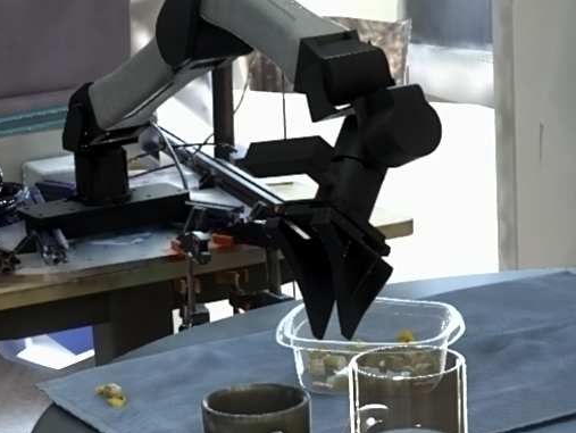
As far as I can tell, pixel (270, 347) is 8 ft from the camera.
Looking through the camera, pixel (331, 41) is about 7 ft away.
Pixel (283, 64) appears at a camera distance of 7 ft.
As far as I can tell, pixel (227, 127) is 10 ft from the camera.
The distance between the lens and pixel (157, 389) is 7 ft.
Checking pixel (50, 236) against pixel (334, 241), the one with less depth is pixel (334, 241).
